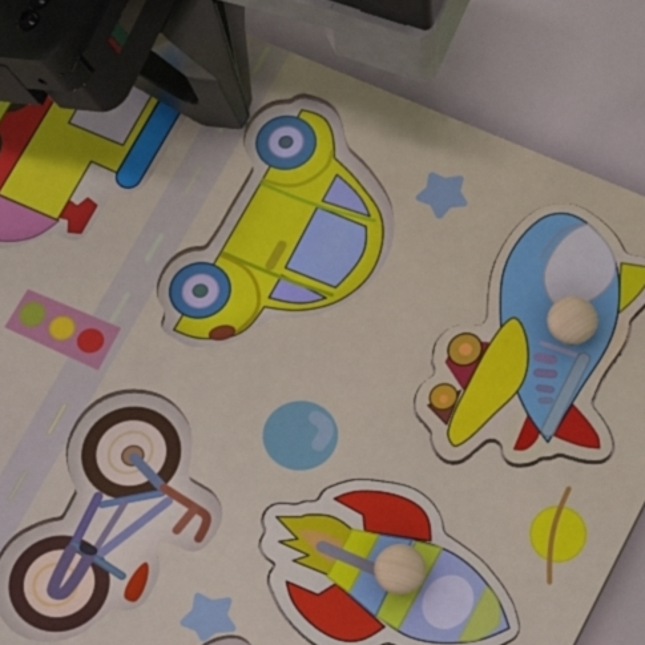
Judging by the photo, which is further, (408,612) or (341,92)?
(341,92)

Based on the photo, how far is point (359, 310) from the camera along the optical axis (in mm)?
783

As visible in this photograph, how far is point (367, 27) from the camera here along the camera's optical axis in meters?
0.691

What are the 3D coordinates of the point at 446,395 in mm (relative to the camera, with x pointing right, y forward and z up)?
(32, 772, -19)

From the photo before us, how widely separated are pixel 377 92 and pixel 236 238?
5.5cm

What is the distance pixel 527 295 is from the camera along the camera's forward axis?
2.564ft

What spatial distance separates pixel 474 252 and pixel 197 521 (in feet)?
0.333

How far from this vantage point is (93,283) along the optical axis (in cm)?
79.0

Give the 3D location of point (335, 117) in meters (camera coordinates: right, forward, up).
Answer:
(0.004, 0.809, 0.055)

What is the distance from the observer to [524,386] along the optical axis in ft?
2.532

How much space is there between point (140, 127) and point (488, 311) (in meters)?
0.109

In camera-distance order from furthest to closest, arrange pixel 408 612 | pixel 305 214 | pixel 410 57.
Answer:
pixel 305 214, pixel 408 612, pixel 410 57

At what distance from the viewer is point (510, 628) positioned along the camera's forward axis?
2.451 ft

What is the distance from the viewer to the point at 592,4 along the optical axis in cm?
82.1

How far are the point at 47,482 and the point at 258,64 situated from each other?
13.0 cm

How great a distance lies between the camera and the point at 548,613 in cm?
74.9

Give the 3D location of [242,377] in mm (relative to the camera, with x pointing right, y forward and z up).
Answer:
(-21, 778, -14)

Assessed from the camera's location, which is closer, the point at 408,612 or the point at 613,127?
the point at 408,612

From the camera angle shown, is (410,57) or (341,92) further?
(341,92)

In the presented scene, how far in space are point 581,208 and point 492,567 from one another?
101 mm

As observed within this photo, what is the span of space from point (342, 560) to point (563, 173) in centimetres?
12.1

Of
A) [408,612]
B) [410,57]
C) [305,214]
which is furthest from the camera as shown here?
[305,214]

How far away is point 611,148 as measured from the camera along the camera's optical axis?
31.64 inches
